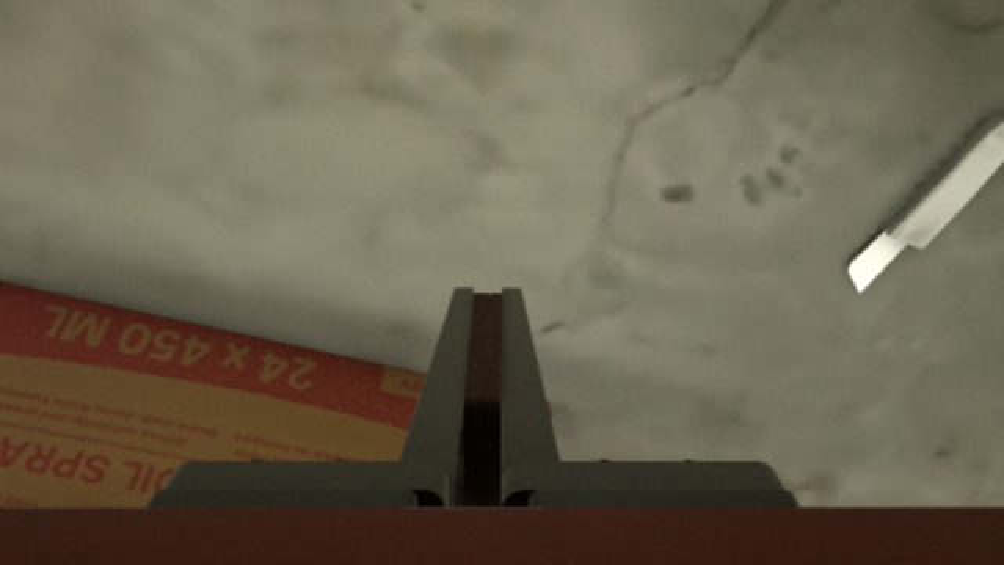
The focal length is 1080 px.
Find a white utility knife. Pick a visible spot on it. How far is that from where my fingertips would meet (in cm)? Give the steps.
Where the fingertips would meet: at (487, 343), depth ≈ 19.6 cm
White utility knife: at (970, 159), depth ≈ 53.3 cm
Forward = object depth - fingertip depth = 53.3 - 19.6 = 33.7 cm
Right of the fingertips ≈ 23.4 cm
Down from the fingertips ≈ -7.2 cm
Total distance = √(forward² + right² + down²) = √(33.7² + 23.4² + (-7.2)²) = 41.7 cm
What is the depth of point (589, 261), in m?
0.593
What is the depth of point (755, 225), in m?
0.574
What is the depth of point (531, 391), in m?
0.143
